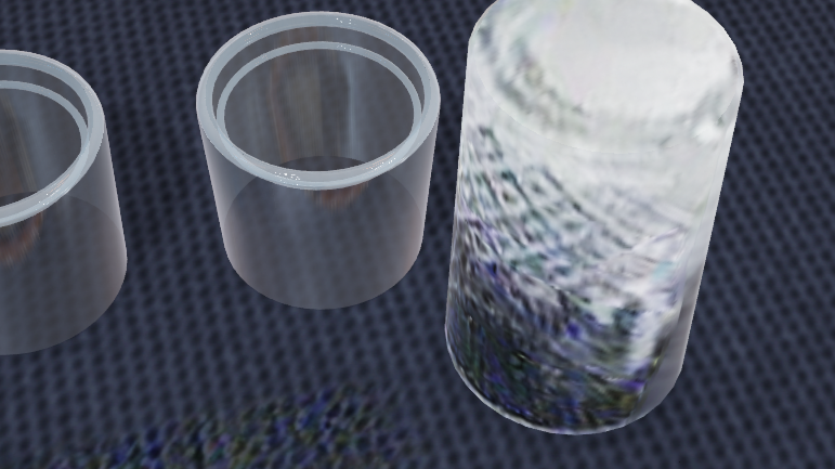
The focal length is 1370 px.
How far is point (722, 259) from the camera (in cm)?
55.0
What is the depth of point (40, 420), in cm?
48.8
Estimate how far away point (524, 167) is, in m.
0.402
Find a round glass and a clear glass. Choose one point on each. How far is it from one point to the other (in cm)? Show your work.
Round glass: pixel (624, 209), depth: about 40.4 cm
Clear glass: pixel (304, 92), depth: about 49.3 cm
Difference across the image: about 11.0 cm
Depth difference = 49.3 - 40.4 = 8.9 cm
Distance = sqrt(difference across the image^2 + depth difference^2) = sqrt(11.0^2 + 8.9^2) = 14.1 cm
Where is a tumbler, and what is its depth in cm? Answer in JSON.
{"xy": [52, 232], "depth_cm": 46.7}
